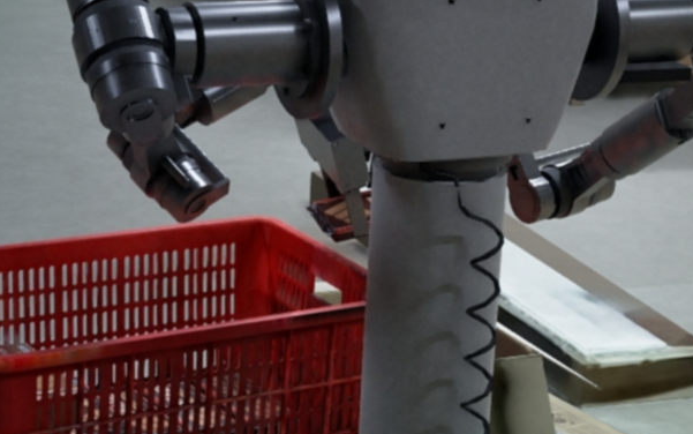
* **distance between the wafer pack at (x=334, y=215) and point (x=640, y=120) (cm):** 51
* **which nearer point (x=691, y=54) vs point (x=2, y=259):** point (x=691, y=54)
* **point (x=291, y=418) depth (from camera) (cm):** 258
